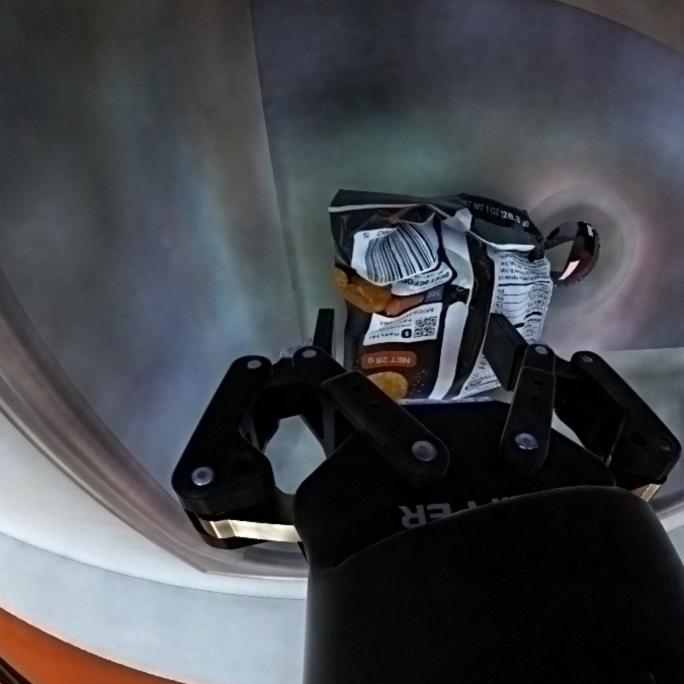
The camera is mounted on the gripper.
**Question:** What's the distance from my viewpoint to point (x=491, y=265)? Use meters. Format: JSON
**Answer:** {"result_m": 0.141}

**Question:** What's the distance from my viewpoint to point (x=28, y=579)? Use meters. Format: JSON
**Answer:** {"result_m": 0.259}

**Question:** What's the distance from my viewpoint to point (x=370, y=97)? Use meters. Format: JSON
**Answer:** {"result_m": 0.122}

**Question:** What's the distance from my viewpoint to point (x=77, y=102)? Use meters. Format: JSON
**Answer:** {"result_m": 0.070}

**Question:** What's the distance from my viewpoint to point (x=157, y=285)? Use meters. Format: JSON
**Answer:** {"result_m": 0.127}

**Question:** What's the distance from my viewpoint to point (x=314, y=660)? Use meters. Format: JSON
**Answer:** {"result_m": 0.039}

